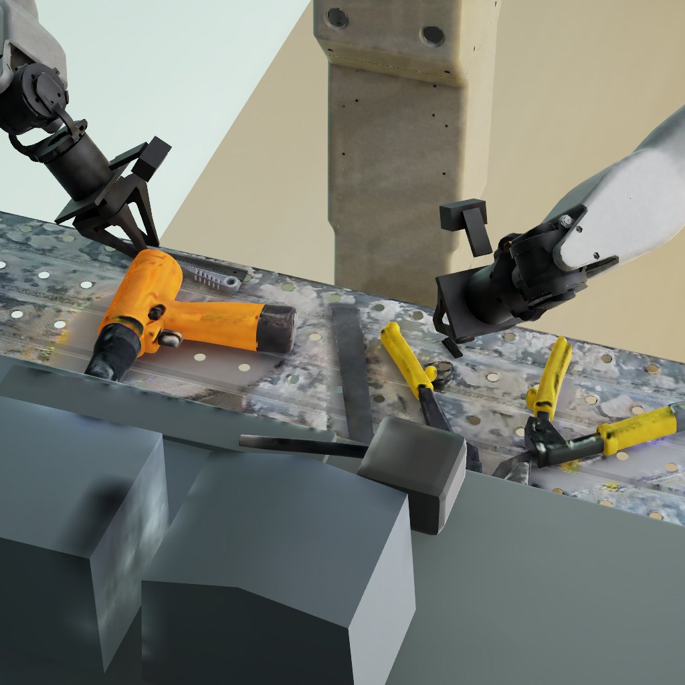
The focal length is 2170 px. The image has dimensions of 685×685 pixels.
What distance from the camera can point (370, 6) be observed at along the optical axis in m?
2.584

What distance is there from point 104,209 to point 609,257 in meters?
0.582

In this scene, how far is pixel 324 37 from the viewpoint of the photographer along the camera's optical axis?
263.5 cm

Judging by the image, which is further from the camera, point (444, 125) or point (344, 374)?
point (444, 125)

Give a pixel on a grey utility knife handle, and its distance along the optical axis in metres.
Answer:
(215,276), 2.376 metres

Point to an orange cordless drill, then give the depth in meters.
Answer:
(166, 319), 2.279 meters

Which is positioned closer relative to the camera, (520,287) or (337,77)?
(520,287)

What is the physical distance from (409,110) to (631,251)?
72.6 cm

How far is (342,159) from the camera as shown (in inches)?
111.38

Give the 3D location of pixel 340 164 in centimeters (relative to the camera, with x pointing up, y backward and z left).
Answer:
(23.3, -283.6, 0.2)

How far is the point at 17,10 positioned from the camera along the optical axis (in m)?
2.394

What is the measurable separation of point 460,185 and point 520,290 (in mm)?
722

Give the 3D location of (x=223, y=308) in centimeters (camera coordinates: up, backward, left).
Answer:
(3.6, -228.2, 12.5)

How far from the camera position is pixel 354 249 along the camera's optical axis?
2.924m

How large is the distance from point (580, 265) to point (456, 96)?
70.7 centimetres

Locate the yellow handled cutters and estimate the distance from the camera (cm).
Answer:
(546, 449), 215.6 cm

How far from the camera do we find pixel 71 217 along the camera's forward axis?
7.674ft

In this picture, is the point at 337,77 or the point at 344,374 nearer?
the point at 344,374

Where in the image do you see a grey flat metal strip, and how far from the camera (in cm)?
(364, 429), 217.7 cm

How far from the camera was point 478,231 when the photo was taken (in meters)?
2.185

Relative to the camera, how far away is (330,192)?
2.873m
